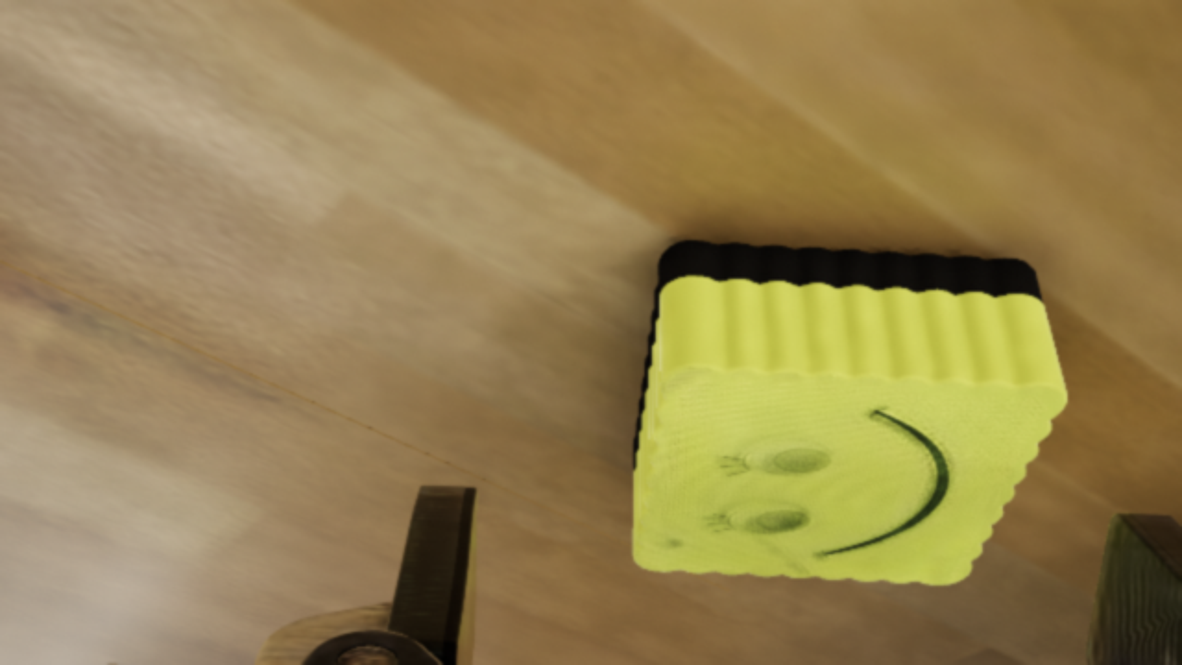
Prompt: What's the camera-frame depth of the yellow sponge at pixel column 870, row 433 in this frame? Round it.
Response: The yellow sponge at pixel column 870, row 433 sits about 17 centimeters away.

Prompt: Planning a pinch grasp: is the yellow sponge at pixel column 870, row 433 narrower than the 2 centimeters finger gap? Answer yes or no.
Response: no

